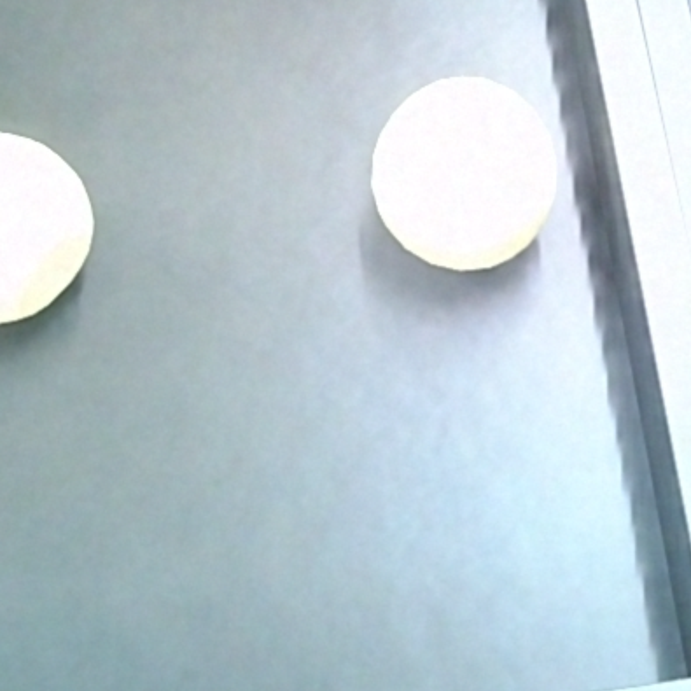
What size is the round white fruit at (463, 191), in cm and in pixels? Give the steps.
True size: about 8.5 cm
Opposite edges: (463, 79), (463, 268)
Size in pixels = 268 - 79 = 189 px
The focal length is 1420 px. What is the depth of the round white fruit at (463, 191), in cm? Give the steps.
Depth = focal length * true size / size in pixels = 1420 * 8.5 / 189 = 63.9 cm
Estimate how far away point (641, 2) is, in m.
0.674
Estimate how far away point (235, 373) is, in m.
0.643
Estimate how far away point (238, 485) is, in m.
0.616
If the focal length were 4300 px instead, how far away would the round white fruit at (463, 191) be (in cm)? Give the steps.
Depth = focal length * true size / size in pixels = 4300 * 8.5 / 189 = 193.4 cm
